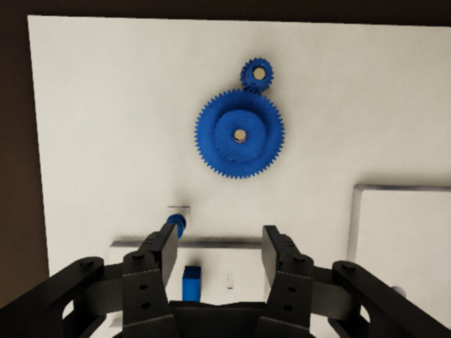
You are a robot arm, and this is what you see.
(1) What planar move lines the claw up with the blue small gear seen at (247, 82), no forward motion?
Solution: right 0.7 inches / up 3.7 inches
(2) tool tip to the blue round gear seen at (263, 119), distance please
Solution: about 3.4 inches
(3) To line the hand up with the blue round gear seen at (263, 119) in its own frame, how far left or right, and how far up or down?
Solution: right 1.2 inches / up 2.8 inches
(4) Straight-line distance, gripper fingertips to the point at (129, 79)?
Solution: about 5.0 inches
